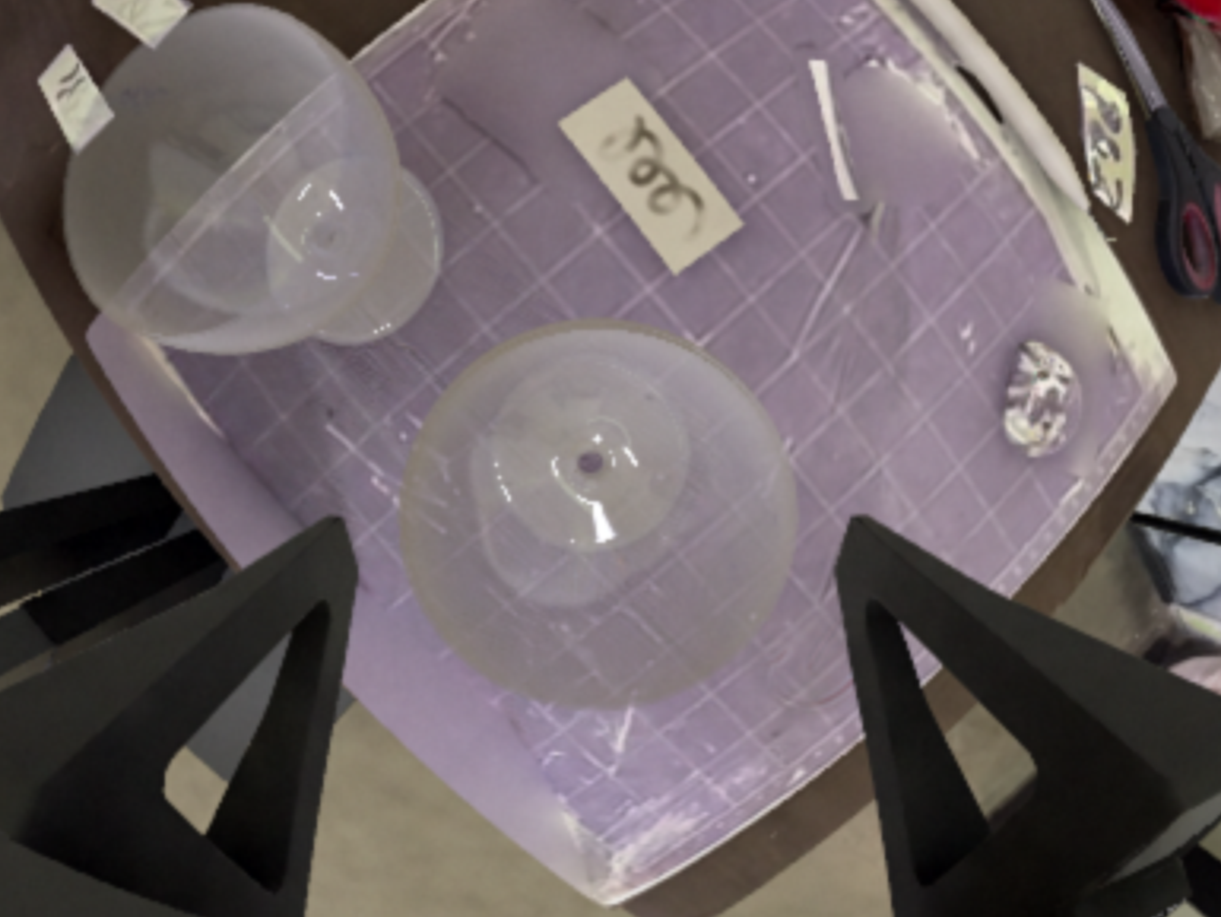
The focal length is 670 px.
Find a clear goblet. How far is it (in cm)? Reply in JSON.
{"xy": [502, 458], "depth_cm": 17.8}
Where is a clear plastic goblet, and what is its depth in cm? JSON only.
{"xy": [293, 157], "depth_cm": 17.7}
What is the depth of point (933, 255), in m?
0.22
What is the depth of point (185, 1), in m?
0.21
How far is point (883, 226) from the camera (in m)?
0.22
